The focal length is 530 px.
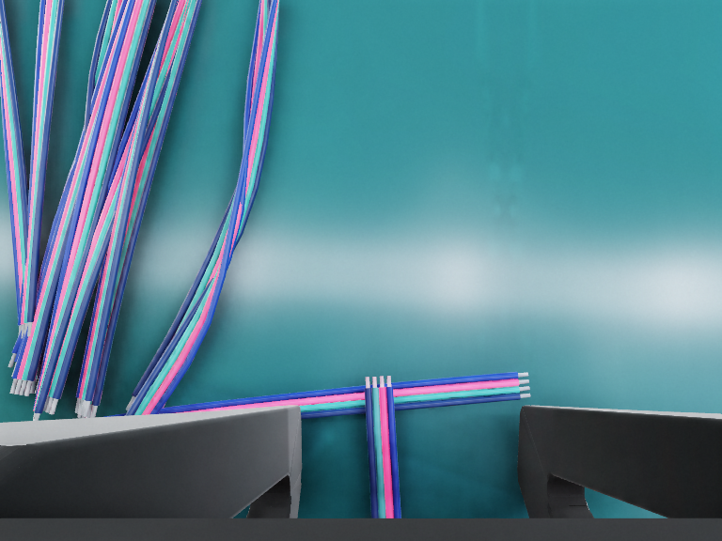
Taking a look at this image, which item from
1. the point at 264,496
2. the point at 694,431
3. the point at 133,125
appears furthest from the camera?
the point at 133,125

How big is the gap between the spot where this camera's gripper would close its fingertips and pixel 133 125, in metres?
0.08

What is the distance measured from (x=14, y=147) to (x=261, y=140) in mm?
51

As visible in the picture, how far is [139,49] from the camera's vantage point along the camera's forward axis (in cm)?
11.1

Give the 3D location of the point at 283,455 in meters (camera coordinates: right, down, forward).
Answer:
(-0.011, 0.026, 0.074)

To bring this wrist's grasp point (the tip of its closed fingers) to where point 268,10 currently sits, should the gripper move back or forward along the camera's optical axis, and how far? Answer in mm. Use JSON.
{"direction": "forward", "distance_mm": 20}

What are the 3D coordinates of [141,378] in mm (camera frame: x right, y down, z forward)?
(-40, 20, 96)

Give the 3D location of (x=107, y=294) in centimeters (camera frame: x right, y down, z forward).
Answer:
(-4.5, 0.4, 9.4)

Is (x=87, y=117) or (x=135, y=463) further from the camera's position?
(x=87, y=117)

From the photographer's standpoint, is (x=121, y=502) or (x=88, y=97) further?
(x=88, y=97)

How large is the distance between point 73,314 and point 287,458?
48 millimetres

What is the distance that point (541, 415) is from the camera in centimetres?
8.3

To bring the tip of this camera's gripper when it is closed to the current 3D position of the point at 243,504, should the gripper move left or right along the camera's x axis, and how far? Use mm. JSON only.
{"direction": "left", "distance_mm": 21}

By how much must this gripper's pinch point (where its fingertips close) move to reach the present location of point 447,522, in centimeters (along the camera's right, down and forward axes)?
(-0.6, -2.3, -7.8)

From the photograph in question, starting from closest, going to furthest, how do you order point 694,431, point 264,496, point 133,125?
1. point 694,431
2. point 264,496
3. point 133,125

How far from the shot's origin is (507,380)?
0.324 feet

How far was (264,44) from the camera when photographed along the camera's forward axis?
111 millimetres

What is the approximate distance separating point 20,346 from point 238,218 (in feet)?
0.15

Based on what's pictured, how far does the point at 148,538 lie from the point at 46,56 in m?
0.12

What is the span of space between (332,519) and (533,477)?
80 mm

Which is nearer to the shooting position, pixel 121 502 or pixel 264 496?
pixel 121 502

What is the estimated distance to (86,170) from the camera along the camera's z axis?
0.332 feet

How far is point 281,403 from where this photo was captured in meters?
0.10

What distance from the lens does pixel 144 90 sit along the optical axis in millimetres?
106

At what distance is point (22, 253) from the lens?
0.337ft

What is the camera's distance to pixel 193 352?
96 millimetres

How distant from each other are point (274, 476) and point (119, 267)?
0.05 meters
